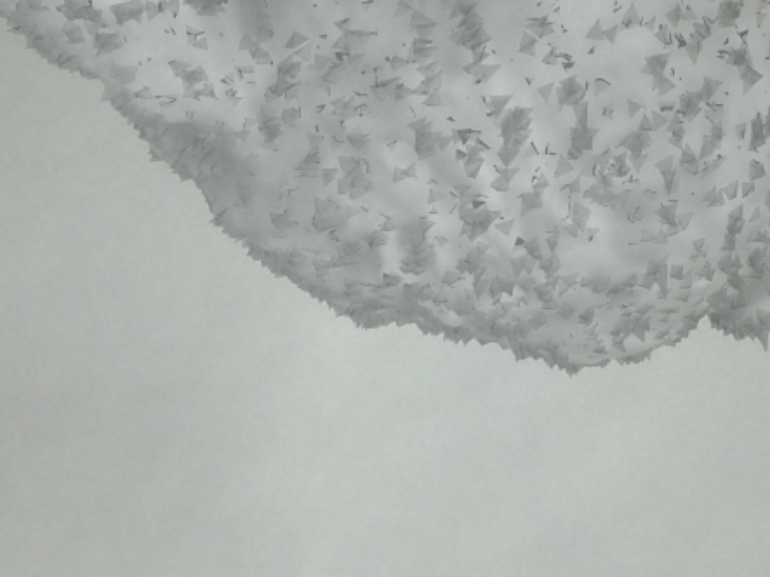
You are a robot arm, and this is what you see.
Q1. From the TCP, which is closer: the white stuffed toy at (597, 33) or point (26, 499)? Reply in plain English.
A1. From the fingertips, the nearer of the white stuffed toy and point (26, 499) is the white stuffed toy.

